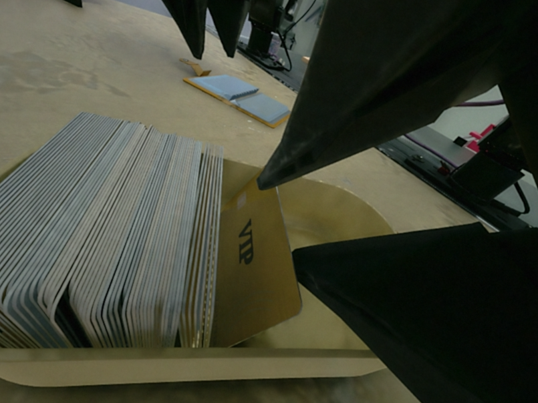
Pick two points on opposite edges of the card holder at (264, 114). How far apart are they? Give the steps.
Actual size ~ 17.0 cm
Edge pixels: (193, 70), (286, 119)
Size in pixels = sqrt((286 - 193)**2 + (119 - 70)**2) = 105 px
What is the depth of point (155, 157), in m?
0.091
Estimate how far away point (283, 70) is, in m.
0.614
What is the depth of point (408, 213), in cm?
26.0
